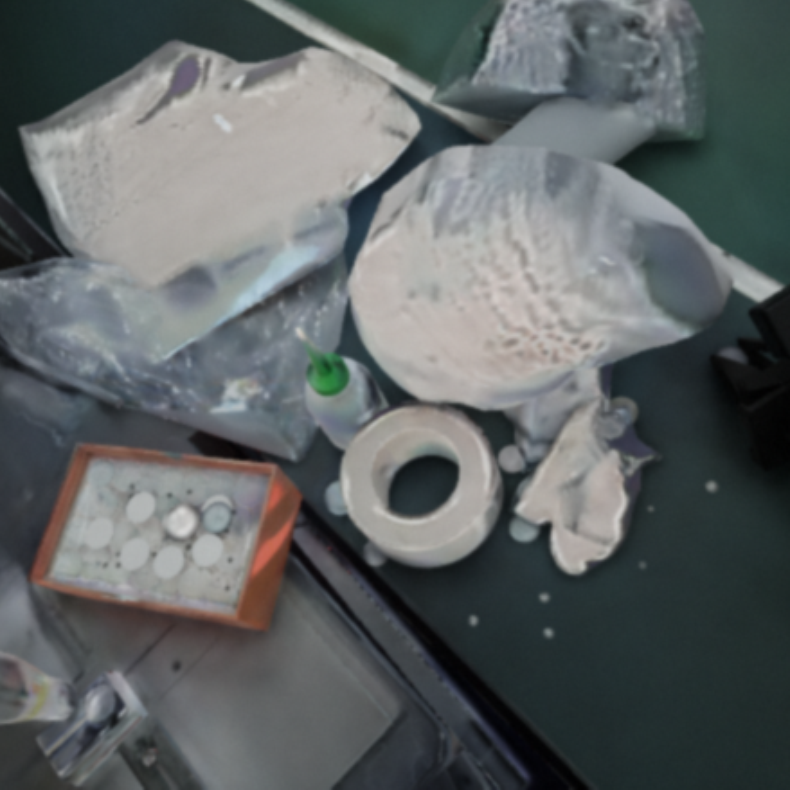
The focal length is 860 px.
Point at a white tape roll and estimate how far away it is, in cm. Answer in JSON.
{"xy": [396, 443], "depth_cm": 72.9}
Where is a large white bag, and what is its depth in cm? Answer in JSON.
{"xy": [493, 299], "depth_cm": 62.0}
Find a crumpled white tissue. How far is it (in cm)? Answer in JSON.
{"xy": [576, 486], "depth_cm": 69.0}
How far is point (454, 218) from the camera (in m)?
0.66
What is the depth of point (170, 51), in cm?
109.2
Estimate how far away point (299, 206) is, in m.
0.87
